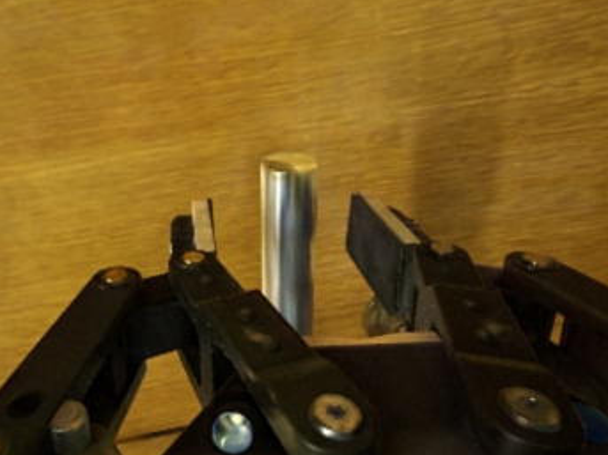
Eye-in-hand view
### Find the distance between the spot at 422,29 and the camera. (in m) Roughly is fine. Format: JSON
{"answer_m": 0.21}

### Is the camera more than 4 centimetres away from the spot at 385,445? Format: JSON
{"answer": true}

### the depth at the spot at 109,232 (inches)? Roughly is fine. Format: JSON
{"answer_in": 8}

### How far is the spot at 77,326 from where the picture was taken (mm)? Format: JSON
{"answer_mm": 91}

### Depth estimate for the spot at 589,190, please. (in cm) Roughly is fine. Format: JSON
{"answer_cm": 28}

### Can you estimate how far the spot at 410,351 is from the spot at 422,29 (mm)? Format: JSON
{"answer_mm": 152}

